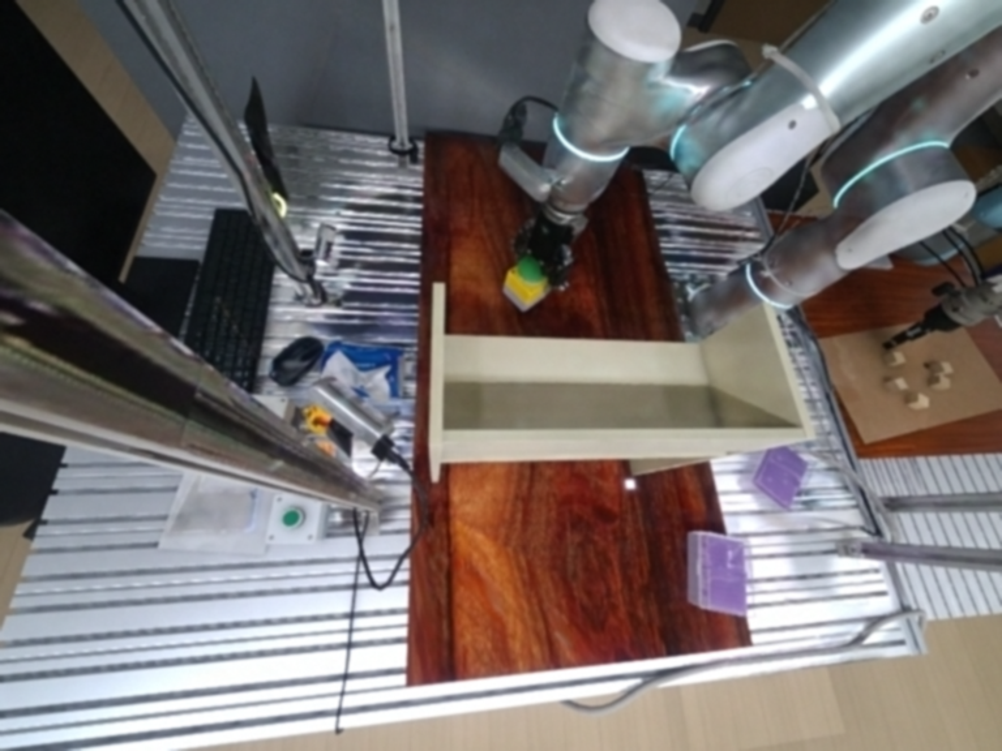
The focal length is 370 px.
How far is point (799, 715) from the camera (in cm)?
131.6
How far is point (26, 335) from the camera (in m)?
0.07
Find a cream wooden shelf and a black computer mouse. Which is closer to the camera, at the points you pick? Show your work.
Cream wooden shelf: at (509, 417), depth ≈ 47.0 cm
Black computer mouse: at (313, 351), depth ≈ 70.5 cm
Comparison: 47.0 < 70.5
Answer: cream wooden shelf
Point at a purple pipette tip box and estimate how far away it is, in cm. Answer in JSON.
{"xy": [719, 574], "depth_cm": 64.7}
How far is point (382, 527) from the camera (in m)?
0.65
